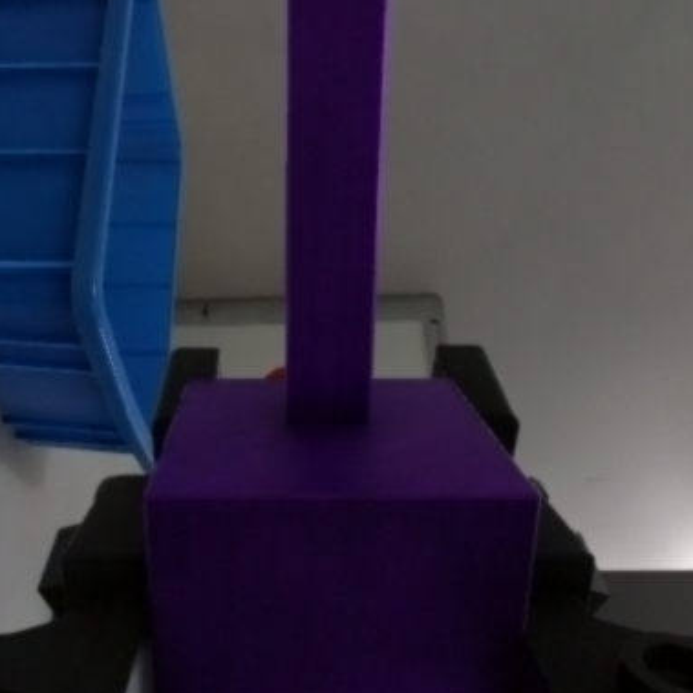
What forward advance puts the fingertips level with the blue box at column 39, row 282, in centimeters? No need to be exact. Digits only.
19
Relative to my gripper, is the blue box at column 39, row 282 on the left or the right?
left
